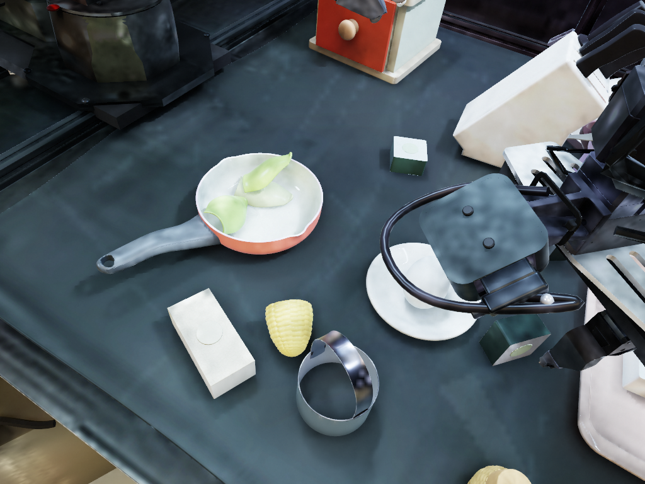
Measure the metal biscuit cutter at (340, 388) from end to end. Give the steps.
True size ≈ 5.8 cm
Opposite edges: (299, 367), (372, 405)
Apparent size = √((372 − 299)² + (405 − 367)²) = 82 px
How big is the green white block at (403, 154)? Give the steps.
True size ≈ 4.4 cm
Opposite edges: (389, 153), (427, 158)
Apparent size = √((427 − 389)² + (158 − 153)²) = 38 px
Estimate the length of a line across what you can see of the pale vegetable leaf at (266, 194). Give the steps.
True size ≈ 5.5 cm
Opposite edges: (236, 189), (292, 199)
Apparent size = √((292 − 236)² + (199 − 189)²) = 57 px
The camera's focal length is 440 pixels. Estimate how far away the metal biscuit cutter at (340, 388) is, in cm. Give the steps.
Distance from the camera = focal length × true size ÷ apparent size = 440 × 5.8 ÷ 82 = 31.1 cm
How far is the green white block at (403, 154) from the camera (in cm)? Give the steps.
Distance from the camera = focal length × true size ÷ apparent size = 440 × 4.4 ÷ 38 = 50.9 cm
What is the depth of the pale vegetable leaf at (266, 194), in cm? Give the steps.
Distance from the camera = focal length × true size ÷ apparent size = 440 × 5.5 ÷ 57 = 42.5 cm
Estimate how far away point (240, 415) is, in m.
0.311
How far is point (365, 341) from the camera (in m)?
0.356
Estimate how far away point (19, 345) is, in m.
0.330
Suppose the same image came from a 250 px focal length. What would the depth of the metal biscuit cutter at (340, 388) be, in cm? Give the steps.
Distance from the camera = focal length × true size ÷ apparent size = 250 × 5.8 ÷ 82 = 17.7 cm
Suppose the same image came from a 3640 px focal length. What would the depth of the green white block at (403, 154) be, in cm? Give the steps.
Distance from the camera = focal length × true size ÷ apparent size = 3640 × 4.4 ÷ 38 = 421.5 cm
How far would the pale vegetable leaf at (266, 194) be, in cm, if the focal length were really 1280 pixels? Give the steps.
Distance from the camera = focal length × true size ÷ apparent size = 1280 × 5.5 ÷ 57 = 123.5 cm
